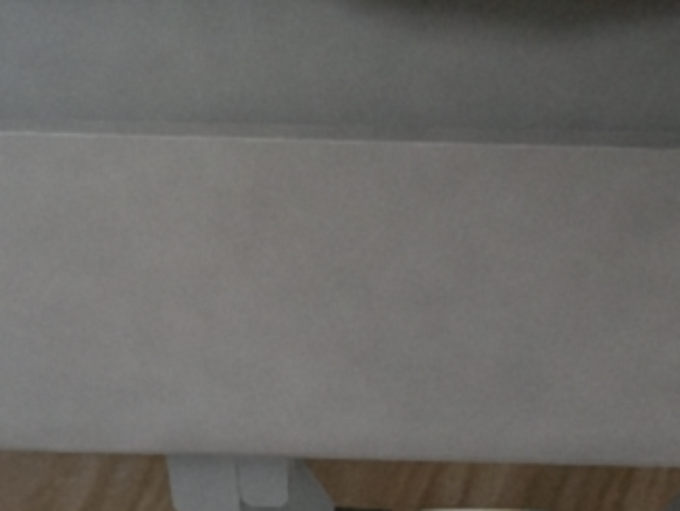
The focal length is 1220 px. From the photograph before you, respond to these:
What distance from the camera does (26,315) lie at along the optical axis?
12.1cm

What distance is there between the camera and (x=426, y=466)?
0.999ft

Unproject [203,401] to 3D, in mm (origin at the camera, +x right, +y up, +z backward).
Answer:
(-14, -15, -125)

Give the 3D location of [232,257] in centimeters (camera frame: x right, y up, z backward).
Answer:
(-1.0, 0.0, -11.7)

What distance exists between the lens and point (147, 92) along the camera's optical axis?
112mm

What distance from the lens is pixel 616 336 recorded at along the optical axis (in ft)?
0.386

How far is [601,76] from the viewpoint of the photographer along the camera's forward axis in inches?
4.23

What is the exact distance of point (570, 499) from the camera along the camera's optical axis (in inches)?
11.72

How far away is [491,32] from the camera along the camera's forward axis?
0.348 feet

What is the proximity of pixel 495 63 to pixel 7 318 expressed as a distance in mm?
53

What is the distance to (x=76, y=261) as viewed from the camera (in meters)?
0.118

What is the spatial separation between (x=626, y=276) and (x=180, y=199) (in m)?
0.042

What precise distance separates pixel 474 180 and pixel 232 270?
0.025 meters

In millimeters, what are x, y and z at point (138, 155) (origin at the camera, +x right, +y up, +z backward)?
(-18, 9, -112)

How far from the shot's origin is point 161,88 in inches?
4.38
